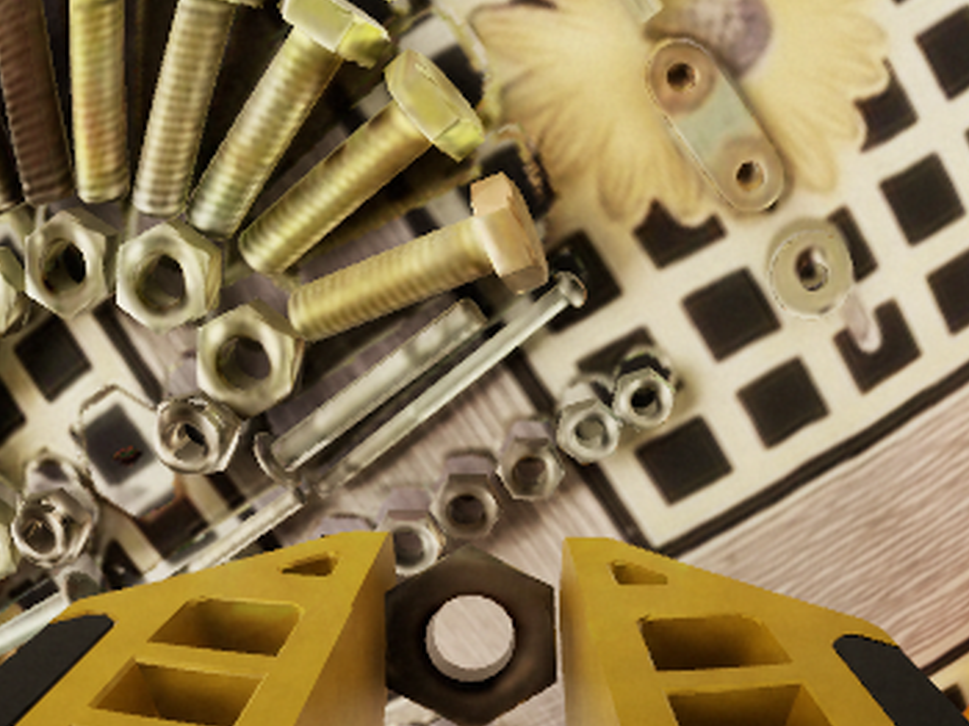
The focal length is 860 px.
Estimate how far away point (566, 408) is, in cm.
14.7
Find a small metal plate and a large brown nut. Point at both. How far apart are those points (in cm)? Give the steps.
Small metal plate: at (704, 120), depth: about 13.8 cm
Large brown nut: at (474, 696), depth: about 8.4 cm
Difference across the image: about 8.1 cm
Depth difference = 13.8 - 8.4 = 5.4 cm
Straight-line distance = sqrt(difference across the image^2 + depth difference^2) = sqrt(8.1^2 + 5.4^2) = 9.7 cm
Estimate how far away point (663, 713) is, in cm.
5.5
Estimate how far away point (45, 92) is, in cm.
13.4
